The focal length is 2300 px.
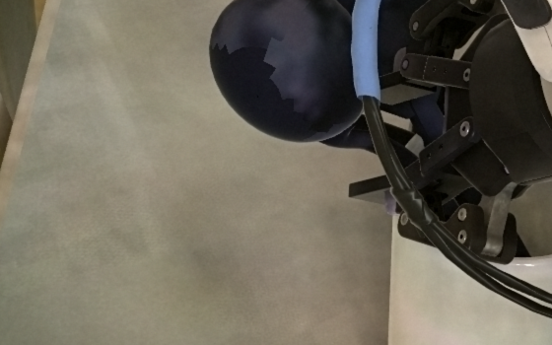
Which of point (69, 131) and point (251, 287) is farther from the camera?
point (69, 131)

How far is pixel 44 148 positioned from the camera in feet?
4.75

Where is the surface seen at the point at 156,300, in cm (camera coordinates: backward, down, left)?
(-134.9, 7.5, 7.0)

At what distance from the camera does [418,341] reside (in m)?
1.18

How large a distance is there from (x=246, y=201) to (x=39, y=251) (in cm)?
13.1

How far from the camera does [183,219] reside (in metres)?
1.40

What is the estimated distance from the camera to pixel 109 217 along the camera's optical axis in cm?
140.1

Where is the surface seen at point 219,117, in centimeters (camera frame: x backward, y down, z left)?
(-147.0, -3.5, 3.6)

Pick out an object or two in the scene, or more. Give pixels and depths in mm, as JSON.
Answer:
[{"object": "dark ladle", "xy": [276, 79], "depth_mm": 1057}]

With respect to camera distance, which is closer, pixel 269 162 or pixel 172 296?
pixel 172 296

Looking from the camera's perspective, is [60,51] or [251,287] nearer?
[251,287]

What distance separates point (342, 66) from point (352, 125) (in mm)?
43

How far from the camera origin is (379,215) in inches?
55.21

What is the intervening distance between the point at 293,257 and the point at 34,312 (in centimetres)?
15.7

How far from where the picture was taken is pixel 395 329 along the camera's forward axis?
1201 mm

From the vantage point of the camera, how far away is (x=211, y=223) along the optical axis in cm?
139.7

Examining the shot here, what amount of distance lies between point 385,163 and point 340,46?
10.8 centimetres

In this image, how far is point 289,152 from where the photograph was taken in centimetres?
144.5
